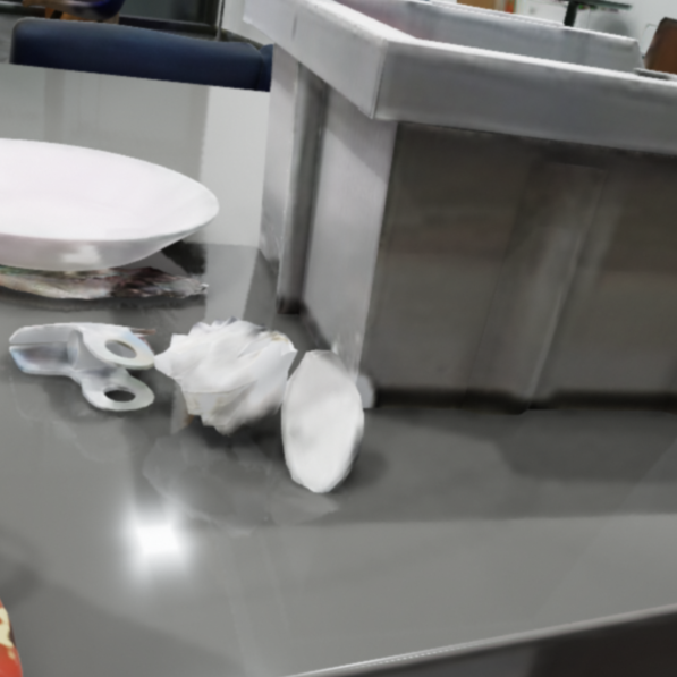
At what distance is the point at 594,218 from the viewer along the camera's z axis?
0.406 m

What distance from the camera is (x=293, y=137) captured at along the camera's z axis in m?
0.462

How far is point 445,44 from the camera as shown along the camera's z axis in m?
0.342

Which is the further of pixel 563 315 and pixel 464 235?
pixel 563 315

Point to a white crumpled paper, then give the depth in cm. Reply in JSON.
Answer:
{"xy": [211, 379], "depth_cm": 35.4}

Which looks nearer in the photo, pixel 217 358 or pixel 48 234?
pixel 217 358

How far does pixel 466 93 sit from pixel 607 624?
0.204 meters

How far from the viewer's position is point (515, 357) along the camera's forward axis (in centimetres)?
42.6

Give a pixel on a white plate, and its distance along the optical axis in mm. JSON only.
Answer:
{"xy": [51, 194], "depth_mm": 606}

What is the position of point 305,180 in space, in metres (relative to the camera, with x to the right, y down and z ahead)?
(-0.018, -0.085, 0.474)

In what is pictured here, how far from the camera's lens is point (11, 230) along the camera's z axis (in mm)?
534

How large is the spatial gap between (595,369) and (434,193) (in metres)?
0.142

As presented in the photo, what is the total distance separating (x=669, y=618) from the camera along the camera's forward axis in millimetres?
327

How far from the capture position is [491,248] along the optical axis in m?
0.398

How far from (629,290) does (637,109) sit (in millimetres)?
100

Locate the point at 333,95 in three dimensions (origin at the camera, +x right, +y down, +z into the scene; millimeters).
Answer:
(-2, -121, 439)

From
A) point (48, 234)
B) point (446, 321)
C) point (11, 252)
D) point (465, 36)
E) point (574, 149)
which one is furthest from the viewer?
point (465, 36)

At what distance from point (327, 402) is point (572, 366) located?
0.148 m

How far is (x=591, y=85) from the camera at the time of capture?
35.4cm
